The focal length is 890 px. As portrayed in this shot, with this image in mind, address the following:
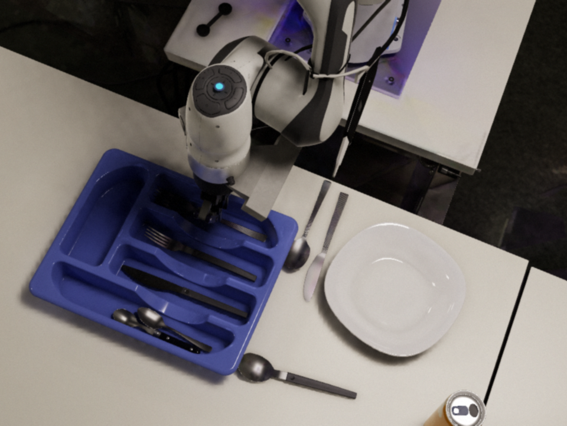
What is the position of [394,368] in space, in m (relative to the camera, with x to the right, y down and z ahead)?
(0.173, 0.244, 1.403)

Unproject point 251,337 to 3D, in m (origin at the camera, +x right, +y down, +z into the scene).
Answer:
(-0.049, 0.190, 1.367)

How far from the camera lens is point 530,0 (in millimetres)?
1719

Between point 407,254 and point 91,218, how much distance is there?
0.525 meters

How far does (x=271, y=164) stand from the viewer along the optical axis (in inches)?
50.20

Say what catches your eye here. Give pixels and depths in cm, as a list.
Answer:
- fork [170, 245]: 146.2 cm
- white plate [404, 299]: 145.0 cm
- black knife [150, 278]: 142.8 cm
- spoon [296, 251]: 147.7 cm
- steel teaspoon [150, 319]: 140.2 cm

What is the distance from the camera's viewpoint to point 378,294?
4.759 feet

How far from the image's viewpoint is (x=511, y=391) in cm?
140.0

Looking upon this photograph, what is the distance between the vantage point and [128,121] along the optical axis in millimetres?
1564

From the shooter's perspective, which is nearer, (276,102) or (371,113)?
(276,102)

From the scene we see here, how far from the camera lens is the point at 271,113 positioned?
1.181 metres

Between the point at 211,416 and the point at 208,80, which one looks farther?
the point at 211,416

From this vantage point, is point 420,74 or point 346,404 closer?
point 346,404

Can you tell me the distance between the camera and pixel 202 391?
136.5cm

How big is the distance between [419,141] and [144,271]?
52.5 centimetres

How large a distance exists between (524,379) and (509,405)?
0.165ft

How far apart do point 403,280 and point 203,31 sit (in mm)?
583

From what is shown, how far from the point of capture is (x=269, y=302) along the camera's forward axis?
1.436m
